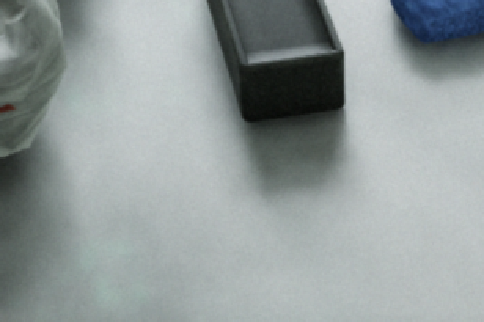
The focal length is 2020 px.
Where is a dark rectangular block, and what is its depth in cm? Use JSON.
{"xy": [280, 19], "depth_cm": 95.0}
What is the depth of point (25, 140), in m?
0.882
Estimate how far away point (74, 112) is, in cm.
93.5
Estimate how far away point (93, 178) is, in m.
0.894
